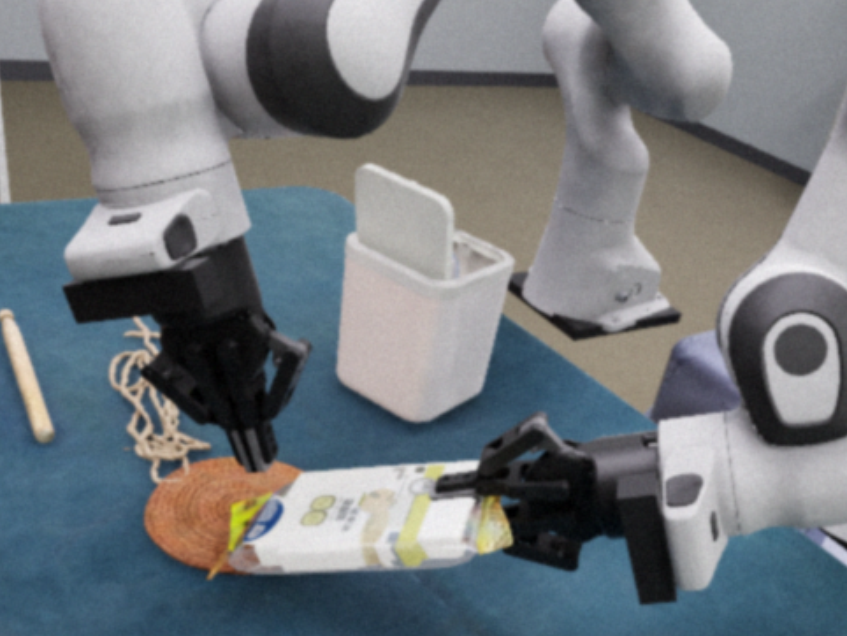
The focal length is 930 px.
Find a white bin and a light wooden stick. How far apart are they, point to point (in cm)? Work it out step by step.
White bin: pixel (399, 311), depth ≈ 92.6 cm
Light wooden stick: pixel (34, 410), depth ≈ 85.0 cm
Gap in the image plane ≈ 33.9 cm
Depth gap = 92.6 - 85.0 = 7.6 cm
Distance = √(gap in the image plane² + depth gap²) = √(33.9² + 7.6²) = 34.7 cm
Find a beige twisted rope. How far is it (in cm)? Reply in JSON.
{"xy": [180, 450], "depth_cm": 86.9}
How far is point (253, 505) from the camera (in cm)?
76.0
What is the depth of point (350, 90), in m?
0.562
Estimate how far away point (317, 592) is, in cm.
75.5
